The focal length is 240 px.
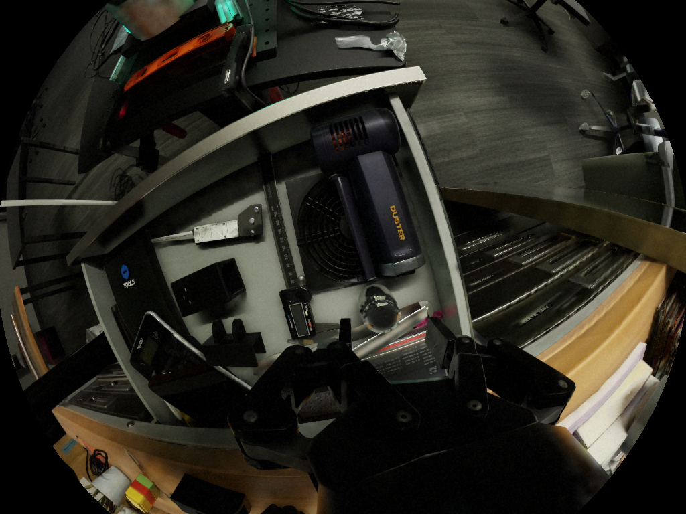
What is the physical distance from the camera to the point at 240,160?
0.234 metres

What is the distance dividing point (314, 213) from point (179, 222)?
190mm

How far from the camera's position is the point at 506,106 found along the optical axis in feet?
3.043

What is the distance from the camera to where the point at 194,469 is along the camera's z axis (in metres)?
0.155

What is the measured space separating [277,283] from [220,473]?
23.6cm

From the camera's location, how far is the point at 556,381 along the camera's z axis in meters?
0.062

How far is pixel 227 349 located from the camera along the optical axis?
252mm

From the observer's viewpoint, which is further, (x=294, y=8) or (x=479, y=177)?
(x=479, y=177)

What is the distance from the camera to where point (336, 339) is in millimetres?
131

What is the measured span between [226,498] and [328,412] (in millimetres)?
177

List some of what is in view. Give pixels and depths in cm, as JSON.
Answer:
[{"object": "drawer", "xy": [471, 278], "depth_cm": 42.7}, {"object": "short cylinder", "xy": [388, 316], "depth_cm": 21.2}]

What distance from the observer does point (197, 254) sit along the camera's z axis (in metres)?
0.273

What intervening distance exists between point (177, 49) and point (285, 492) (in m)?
0.539

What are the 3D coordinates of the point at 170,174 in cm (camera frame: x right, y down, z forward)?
(-17.3, -8.3, 18.7)

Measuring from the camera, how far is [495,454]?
0.99 inches

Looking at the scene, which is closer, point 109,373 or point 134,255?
point 134,255

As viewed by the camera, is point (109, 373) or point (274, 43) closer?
point (274, 43)

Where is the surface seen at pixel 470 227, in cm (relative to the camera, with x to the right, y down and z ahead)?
(61.4, -14.0, 103.2)
